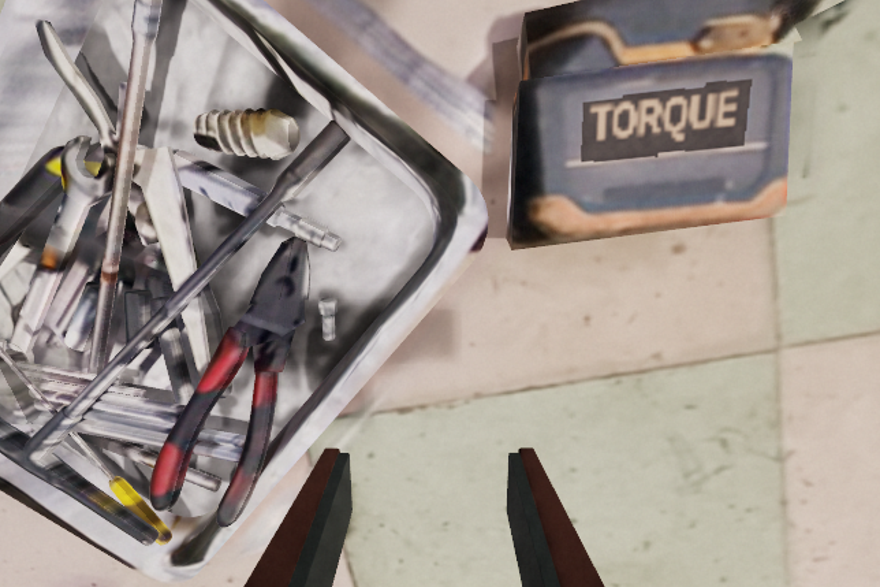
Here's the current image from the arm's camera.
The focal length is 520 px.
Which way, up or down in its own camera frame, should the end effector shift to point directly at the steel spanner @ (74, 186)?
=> Up.
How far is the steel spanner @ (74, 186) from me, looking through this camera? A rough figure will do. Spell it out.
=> Twenty-nine centimetres.
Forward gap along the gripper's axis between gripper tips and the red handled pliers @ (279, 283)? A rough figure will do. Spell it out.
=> Seventeen centimetres.
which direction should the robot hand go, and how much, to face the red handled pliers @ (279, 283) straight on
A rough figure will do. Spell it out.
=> Nine centimetres left / three centimetres up.
